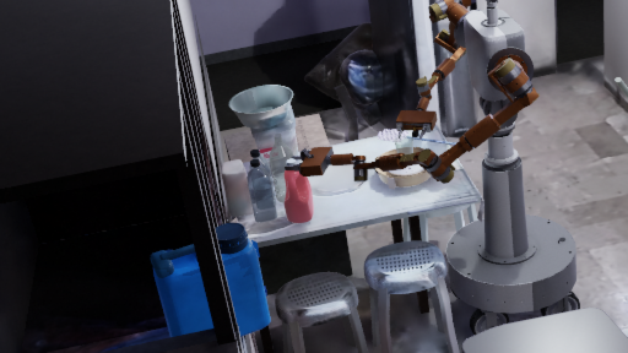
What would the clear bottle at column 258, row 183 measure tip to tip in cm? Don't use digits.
twenty-three centimetres
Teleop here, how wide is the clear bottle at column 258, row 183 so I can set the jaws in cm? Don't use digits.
nine centimetres
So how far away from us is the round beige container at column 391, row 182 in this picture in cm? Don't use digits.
four hundred seven centimetres
